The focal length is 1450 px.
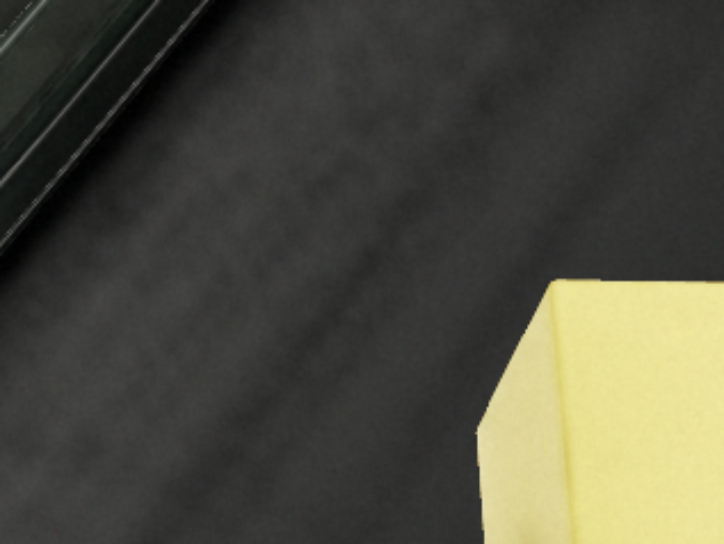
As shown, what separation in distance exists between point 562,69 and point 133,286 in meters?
0.105

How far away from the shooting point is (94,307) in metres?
0.309

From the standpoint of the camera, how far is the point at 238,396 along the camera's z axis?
0.973 ft

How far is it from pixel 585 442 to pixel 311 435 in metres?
0.189

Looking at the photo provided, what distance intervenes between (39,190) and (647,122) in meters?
0.132

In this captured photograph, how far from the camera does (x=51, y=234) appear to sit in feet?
1.041

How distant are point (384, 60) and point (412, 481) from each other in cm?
9.7

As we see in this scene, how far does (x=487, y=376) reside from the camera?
0.959 ft

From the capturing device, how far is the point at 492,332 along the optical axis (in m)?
0.296

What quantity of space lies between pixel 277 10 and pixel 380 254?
6.8cm

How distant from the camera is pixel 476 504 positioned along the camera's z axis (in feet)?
0.925

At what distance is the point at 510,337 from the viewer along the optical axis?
11.63 inches

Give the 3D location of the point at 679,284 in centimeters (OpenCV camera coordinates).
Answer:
(2.4, 0.1, 11.1)

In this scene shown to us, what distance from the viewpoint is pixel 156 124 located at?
326 mm

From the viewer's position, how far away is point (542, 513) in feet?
0.368

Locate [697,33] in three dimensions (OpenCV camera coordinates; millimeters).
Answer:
(73, -52, 320)

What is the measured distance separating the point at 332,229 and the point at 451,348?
3.7 centimetres

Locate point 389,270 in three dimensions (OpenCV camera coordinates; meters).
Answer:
(0.006, 0.000, 0.304)
